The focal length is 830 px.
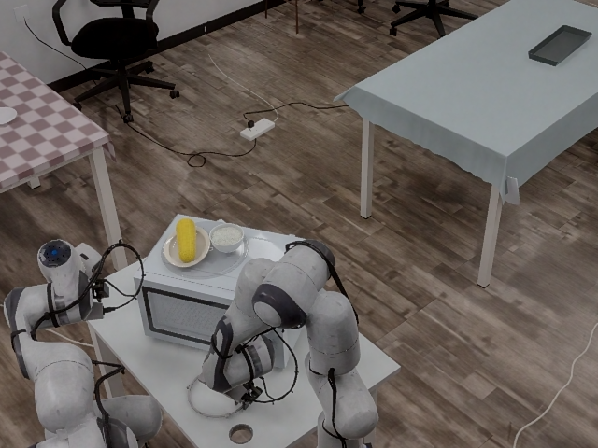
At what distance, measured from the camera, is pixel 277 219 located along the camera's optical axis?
4.137 meters

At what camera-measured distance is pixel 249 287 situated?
1.771 m

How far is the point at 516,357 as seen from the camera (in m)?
3.396

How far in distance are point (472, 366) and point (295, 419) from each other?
1.319m

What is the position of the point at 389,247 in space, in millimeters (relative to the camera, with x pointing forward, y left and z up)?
(3948, -430, -114)

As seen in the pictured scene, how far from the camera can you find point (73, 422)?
150.0 centimetres

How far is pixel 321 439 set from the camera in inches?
77.93

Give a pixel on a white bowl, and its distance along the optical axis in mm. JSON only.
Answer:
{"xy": [235, 245], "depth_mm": 2358}

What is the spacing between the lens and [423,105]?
3511mm

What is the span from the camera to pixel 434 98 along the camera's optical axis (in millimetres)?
3555

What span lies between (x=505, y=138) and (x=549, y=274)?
808mm

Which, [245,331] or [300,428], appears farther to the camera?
[300,428]

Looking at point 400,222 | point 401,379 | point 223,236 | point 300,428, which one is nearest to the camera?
point 300,428

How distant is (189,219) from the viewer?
2.426 metres

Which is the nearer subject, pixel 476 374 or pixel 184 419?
pixel 184 419

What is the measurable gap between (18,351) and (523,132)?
2.328 m

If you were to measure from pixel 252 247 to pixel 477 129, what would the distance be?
1.353 m

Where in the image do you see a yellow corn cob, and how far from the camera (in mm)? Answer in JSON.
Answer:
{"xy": [184, 237], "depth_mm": 2374}

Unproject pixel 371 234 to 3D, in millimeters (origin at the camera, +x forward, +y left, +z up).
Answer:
(4027, -352, -52)
